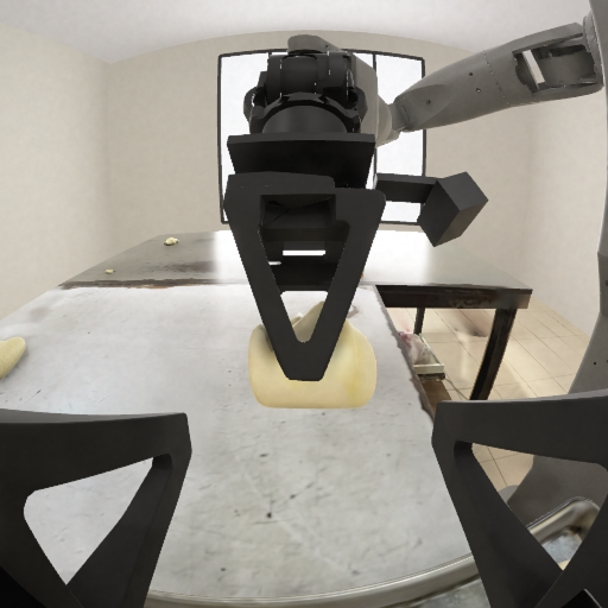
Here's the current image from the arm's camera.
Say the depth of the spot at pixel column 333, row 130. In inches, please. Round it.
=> The range from the camera to the spot at pixel column 333, row 130 is 6 in.
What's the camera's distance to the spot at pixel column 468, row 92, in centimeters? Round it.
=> The distance between the lens and the spot at pixel column 468, row 92 is 38 cm.
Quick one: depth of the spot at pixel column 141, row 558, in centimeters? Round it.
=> The spot at pixel column 141, row 558 is at a depth of 4 cm.
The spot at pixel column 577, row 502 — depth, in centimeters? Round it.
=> The distance between the lens and the spot at pixel column 577, row 502 is 16 cm.
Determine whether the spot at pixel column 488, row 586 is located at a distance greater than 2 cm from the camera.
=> yes
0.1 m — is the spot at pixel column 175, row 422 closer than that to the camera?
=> yes
